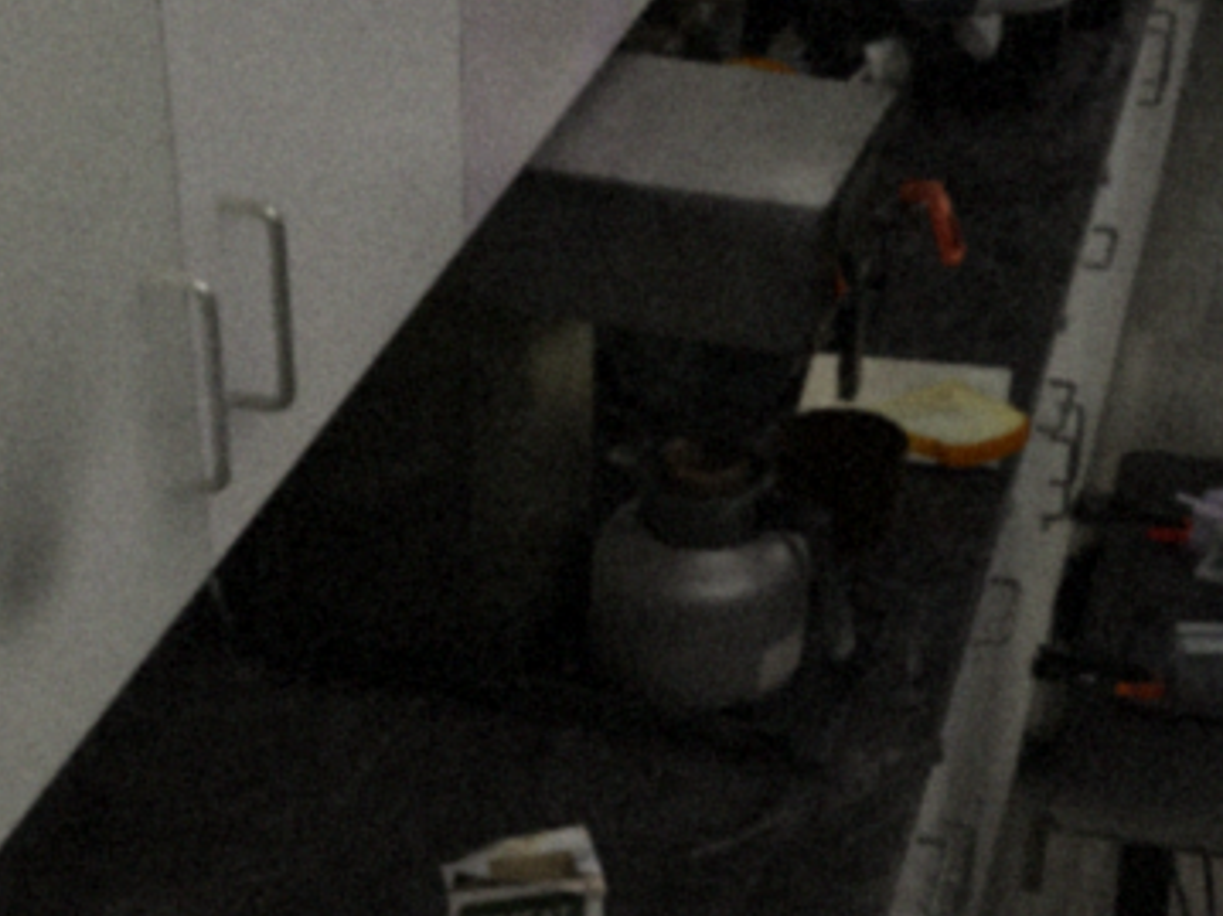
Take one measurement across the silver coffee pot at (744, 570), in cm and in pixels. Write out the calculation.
True size ~ 18.7 cm
Edge pixels: (592, 575), (844, 575)
Size in the image = 844 - 592 = 252 px
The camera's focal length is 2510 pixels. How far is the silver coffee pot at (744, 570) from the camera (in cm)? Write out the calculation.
Depth = focal length * true size / size in the image = 2510 * 18.7 / 252 = 186.3 cm
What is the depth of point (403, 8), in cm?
135.8
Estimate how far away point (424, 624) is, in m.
1.885
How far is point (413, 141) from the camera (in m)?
1.409
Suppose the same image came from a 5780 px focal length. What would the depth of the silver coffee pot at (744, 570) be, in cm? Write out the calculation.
Depth = focal length * true size / size in the image = 5780 * 18.7 / 252 = 428.9 cm
